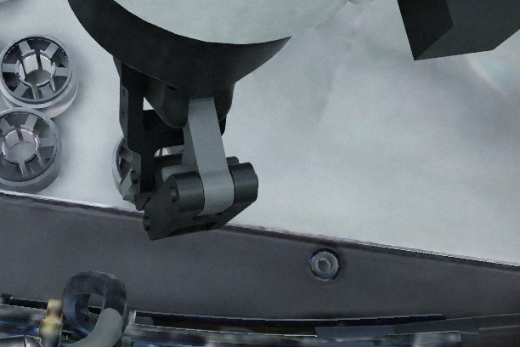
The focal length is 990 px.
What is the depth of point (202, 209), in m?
0.293
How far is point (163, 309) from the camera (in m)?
0.420
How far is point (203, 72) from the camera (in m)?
0.270
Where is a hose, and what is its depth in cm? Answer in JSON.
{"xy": [84, 282], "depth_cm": 31.9}
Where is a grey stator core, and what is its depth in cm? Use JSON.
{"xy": [15, 77], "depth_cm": 44.7}
